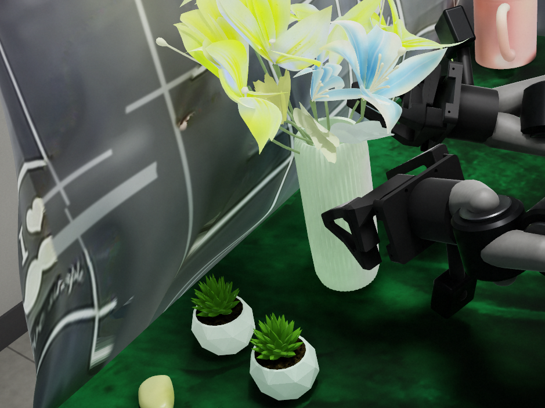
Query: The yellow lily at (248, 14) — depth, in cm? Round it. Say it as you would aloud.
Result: seventy-six centimetres
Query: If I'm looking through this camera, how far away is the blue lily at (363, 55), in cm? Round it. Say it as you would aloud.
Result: seventy-eight centimetres
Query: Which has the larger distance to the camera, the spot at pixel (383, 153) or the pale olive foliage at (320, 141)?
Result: the spot at pixel (383, 153)
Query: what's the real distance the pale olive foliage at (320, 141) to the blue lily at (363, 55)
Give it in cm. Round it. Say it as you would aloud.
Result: ten centimetres
